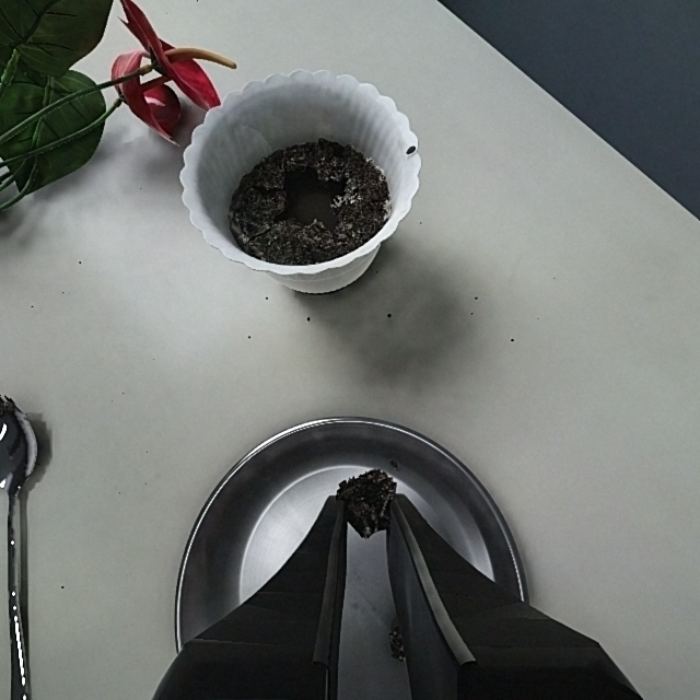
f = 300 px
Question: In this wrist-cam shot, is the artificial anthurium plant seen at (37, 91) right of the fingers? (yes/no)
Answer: no

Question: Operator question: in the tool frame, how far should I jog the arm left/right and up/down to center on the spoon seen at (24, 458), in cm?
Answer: 23.3 to the left and 2.7 down

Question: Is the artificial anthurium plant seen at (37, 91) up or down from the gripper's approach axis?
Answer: up

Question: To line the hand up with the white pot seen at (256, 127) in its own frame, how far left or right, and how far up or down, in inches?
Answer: 2.4 to the left and 7.2 up

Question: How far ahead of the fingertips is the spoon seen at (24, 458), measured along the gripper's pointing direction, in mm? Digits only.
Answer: 102

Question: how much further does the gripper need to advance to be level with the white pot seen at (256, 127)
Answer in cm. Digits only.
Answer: 9.5

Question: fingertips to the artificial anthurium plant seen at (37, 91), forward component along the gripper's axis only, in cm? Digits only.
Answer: 15.8

